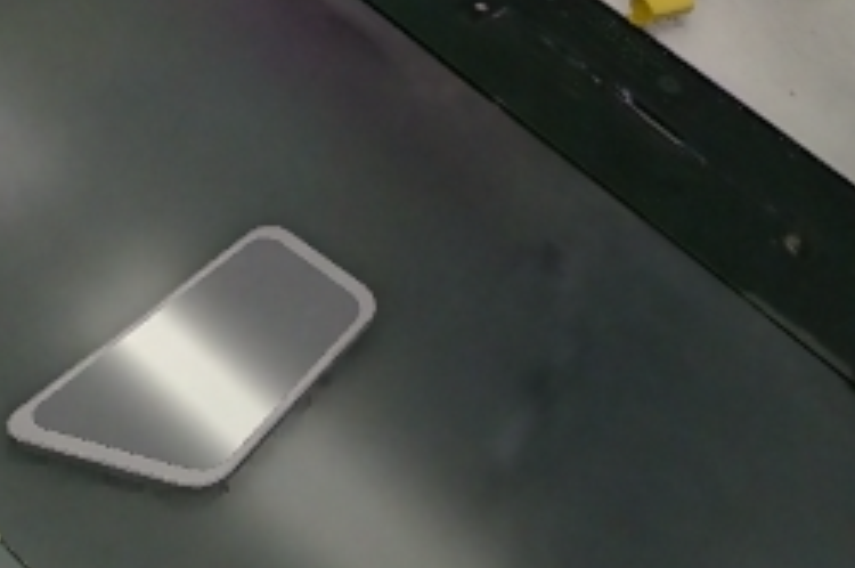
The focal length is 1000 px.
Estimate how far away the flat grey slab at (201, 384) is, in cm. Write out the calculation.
True span ≈ 15.7 cm
Edge pixels: (92, 468), (347, 274)
Span in the image = sqrt((347 - 92)^2 + (468 - 274)^2) = 320 px
Depth = focal length * true span / span in the image = 1000 * 15.7 / 320 = 49.1 cm
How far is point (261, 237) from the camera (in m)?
0.507
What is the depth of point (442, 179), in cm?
56.7
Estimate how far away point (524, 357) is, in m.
0.515
